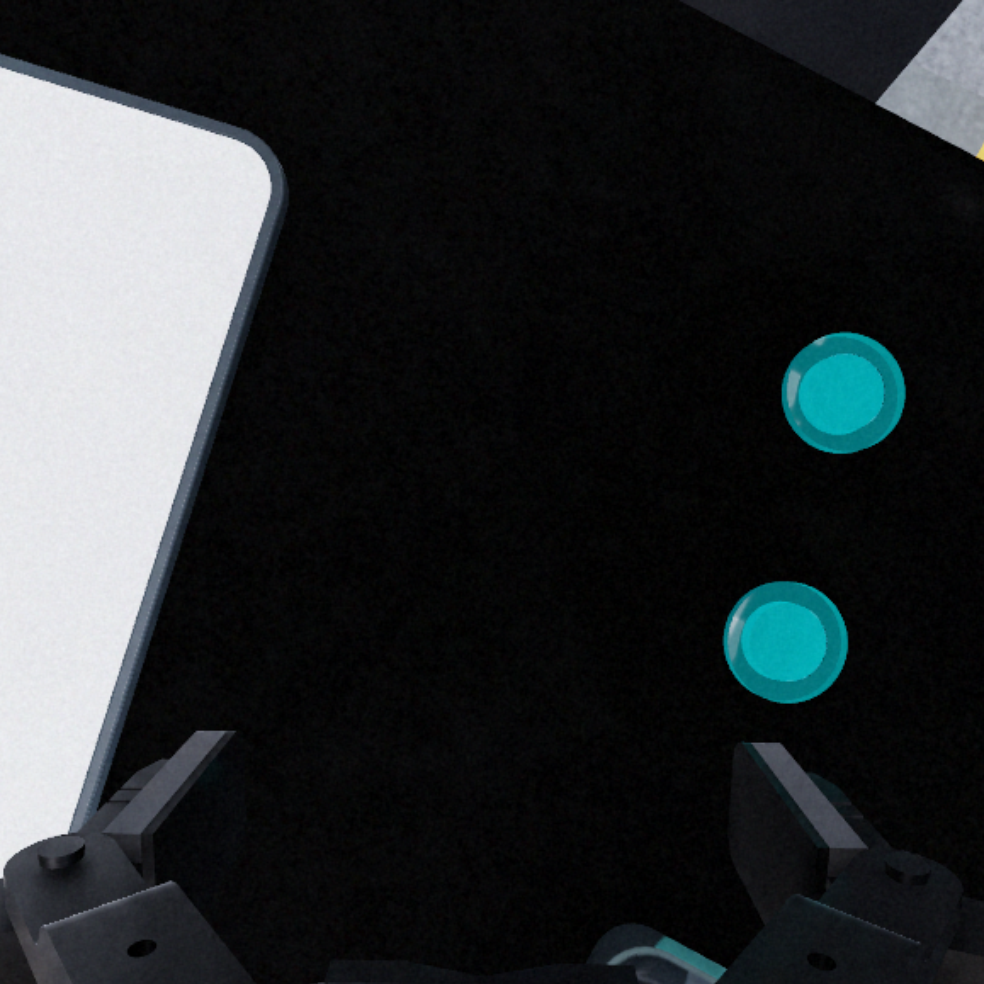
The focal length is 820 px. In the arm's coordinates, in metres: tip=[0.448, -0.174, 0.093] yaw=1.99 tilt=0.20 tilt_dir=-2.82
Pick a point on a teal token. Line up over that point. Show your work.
Teal token: at (765, 650)
Going straight down, the gripper lands at: (486, 725)
Error right in the image ≈ 0.064 m
Error up in the image ≈ 0.019 m
Image right, in the arm's axes = (cos(yaw), sin(yaw)) = (cos(1.99), sin(1.99)) = (-0.407, 0.913)
Image up, in the arm's axes = (-sin(yaw), cos(yaw)) = (-0.913, -0.407)
Move = error right · image right + error up · image up = 0.064 · (-0.407, 0.913) + 0.019 · (-0.913, -0.407) = (-0.043, 0.051) m
Goal = tip + move = (0.448, -0.174) + (-0.043, 0.051) = (0.405, -0.123) m
Distance to move = √((-0.043)² + 0.051²) = 0.067 m
Lined up before the move (within 0.02 m)? 0.067 ≥ 0.02, so no
